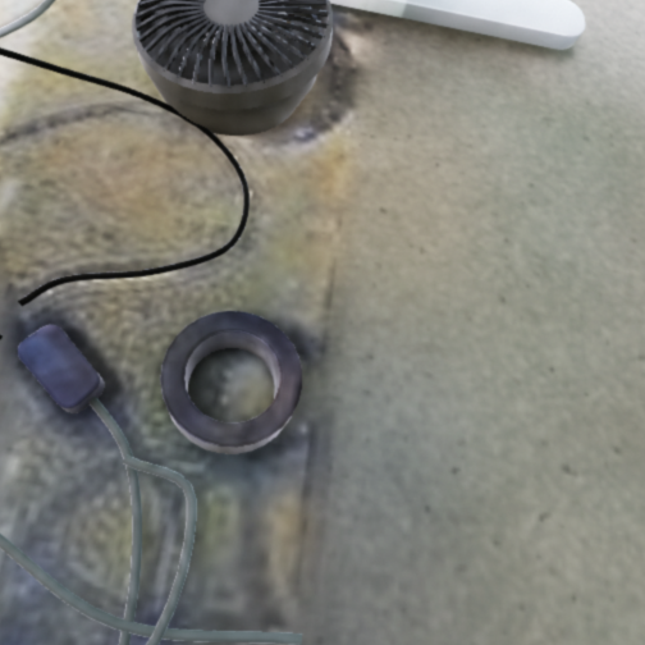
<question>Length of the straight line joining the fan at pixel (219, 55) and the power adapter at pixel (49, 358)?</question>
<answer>35.6 cm.</answer>
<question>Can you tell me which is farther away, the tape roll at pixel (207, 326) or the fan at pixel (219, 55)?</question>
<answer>The fan.</answer>
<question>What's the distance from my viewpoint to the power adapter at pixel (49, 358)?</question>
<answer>41.7 cm.</answer>
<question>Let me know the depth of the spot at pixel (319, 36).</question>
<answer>52.4 cm.</answer>
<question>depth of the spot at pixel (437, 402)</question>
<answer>49.7 cm.</answer>
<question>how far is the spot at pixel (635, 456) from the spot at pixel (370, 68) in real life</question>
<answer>52.8 cm.</answer>
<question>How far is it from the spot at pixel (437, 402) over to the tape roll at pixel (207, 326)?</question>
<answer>23.1 cm.</answer>
